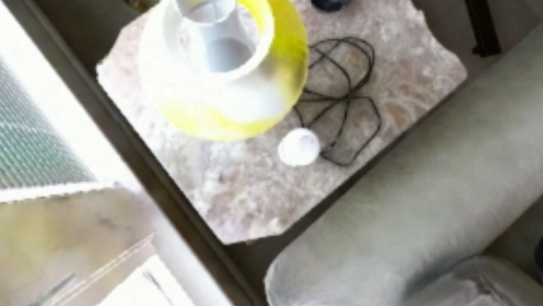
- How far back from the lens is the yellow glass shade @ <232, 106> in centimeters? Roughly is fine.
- 43 cm
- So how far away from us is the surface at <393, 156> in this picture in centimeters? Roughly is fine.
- 77 cm
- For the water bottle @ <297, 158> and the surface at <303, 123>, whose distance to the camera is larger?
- the surface at <303, 123>
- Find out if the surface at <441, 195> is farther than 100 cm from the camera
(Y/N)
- N
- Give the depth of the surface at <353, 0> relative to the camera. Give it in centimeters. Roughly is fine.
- 84 cm
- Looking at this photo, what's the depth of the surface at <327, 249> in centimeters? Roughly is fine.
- 70 cm
